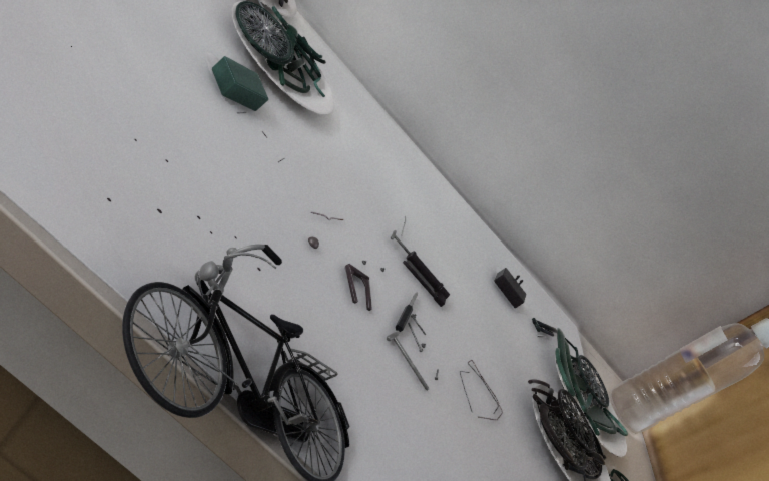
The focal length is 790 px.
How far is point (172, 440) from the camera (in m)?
1.27
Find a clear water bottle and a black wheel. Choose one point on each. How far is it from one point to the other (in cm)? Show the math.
Clear water bottle: at (714, 352), depth ≈ 94.4 cm
Black wheel: at (564, 391), depth ≈ 79.2 cm
Gap across the image ≈ 21.5 cm
Depth gap = 94.4 - 79.2 = 15.2 cm
Straight-line distance = sqrt(gap across the image^2 + depth gap^2) = sqrt(21.5^2 + 15.2^2) = 26.3 cm
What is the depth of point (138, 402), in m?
1.24
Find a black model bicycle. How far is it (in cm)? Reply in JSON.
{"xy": [280, 418], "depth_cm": 42.7}
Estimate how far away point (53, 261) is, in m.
0.39
